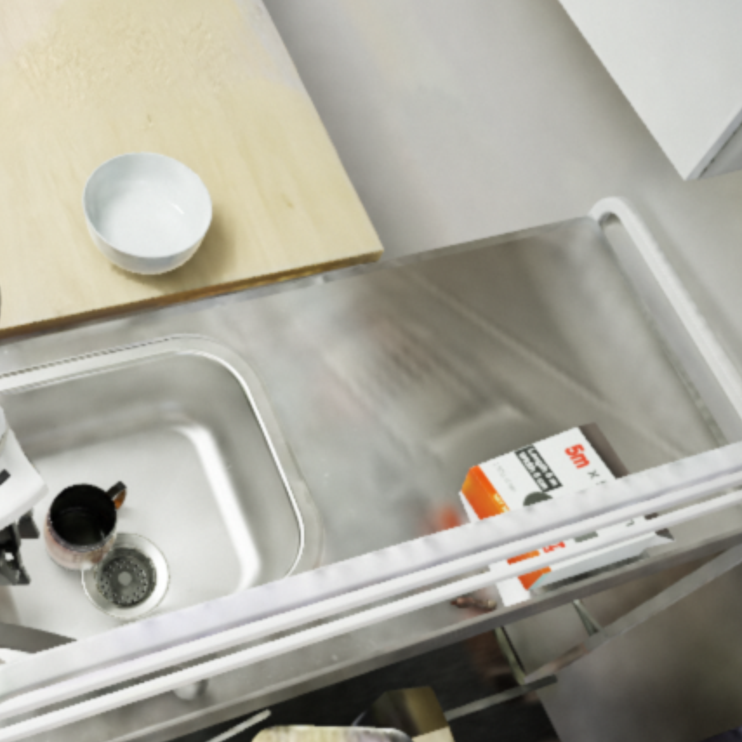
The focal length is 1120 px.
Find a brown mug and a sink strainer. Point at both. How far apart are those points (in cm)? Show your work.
Brown mug: pixel (77, 516), depth ≈ 151.8 cm
Sink strainer: pixel (132, 581), depth ≈ 152.6 cm
Gap across the image ≈ 11.6 cm
Depth gap = 152.6 - 151.8 = 0.8 cm
Total distance = √(gap across the image² + depth gap²) = √(11.6² + 0.8²) = 11.6 cm
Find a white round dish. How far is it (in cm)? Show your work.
Position in the image: (150, 200)
Edges: (85, 213), (211, 213)
Size in the image = 211 - 85 = 126 px
Actual size ≈ 17.3 cm
Depth = focal length · actual size / size in the image = 1120 · 17.3 / 126 = 153.8 cm
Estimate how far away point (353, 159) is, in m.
2.457
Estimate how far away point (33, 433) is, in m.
1.542
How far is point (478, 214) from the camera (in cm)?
206.5
